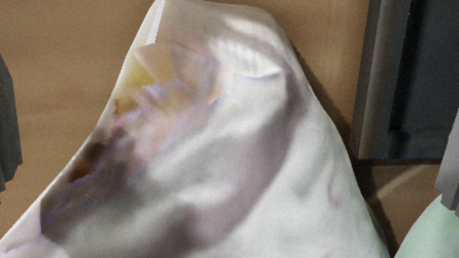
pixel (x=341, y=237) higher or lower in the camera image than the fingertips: lower
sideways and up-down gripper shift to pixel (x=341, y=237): right: 3.0 cm and down: 4.9 cm
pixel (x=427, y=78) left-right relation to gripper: right
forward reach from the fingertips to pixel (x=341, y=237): 2.7 cm
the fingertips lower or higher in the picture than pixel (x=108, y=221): higher
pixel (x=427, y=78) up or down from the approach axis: down
